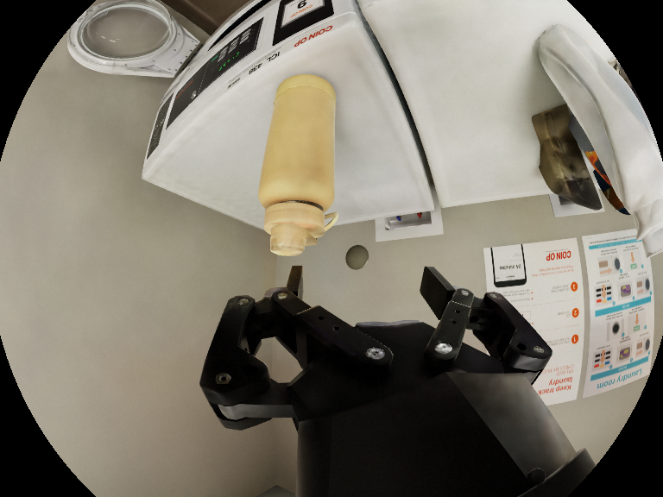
Input: Range to the yellow water bottle at (x=306, y=102)?
Output: around 262 mm
Input: distance from the yellow water bottle at (x=306, y=102) to the spot at pixel (x=528, y=361)?
Output: around 327 mm
Input: What's the distance from my viewpoint to the spot at pixel (x=528, y=361)?
Output: around 65 mm
Input: Looking at this photo, is the spot at pixel (x=161, y=404) or the spot at pixel (x=341, y=402) farther from where the picture was taken?
Output: the spot at pixel (x=161, y=404)
Input: Between the spot at pixel (x=138, y=203) and the spot at pixel (x=277, y=257), which is further from where the shot was taken?
Output: the spot at pixel (x=277, y=257)
Input: Which is closer to the camera if you compare the spot at pixel (x=186, y=415) and the spot at pixel (x=327, y=185)?
Output: the spot at pixel (x=327, y=185)
